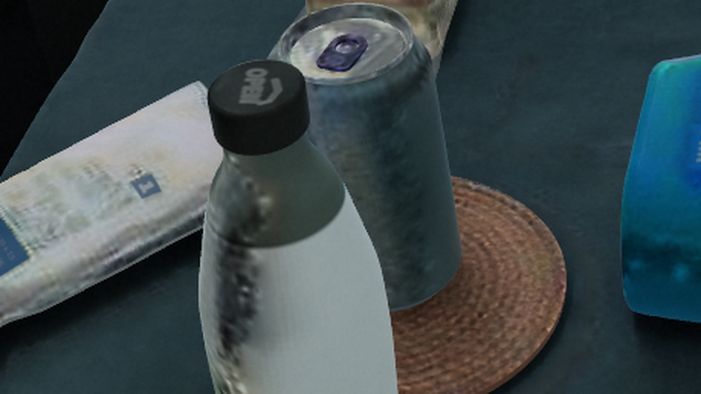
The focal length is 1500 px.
### which is deeper the spot at x=663, y=32 or the spot at x=659, y=271
the spot at x=663, y=32

### which is deeper the spot at x=640, y=228 or the spot at x=2, y=226
the spot at x=2, y=226

### which is deeper the spot at x=301, y=229 or the spot at x=40, y=248
the spot at x=40, y=248

